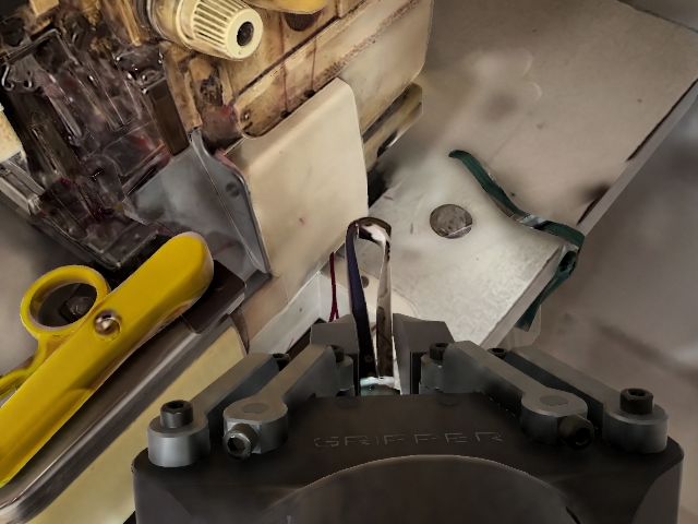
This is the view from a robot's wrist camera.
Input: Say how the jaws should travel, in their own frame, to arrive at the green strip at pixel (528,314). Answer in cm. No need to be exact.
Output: right 11 cm; down 5 cm; forward 19 cm
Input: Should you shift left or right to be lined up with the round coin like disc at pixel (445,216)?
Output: right
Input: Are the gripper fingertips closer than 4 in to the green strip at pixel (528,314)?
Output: no
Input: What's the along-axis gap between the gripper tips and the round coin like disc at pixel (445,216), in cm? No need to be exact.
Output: 14 cm
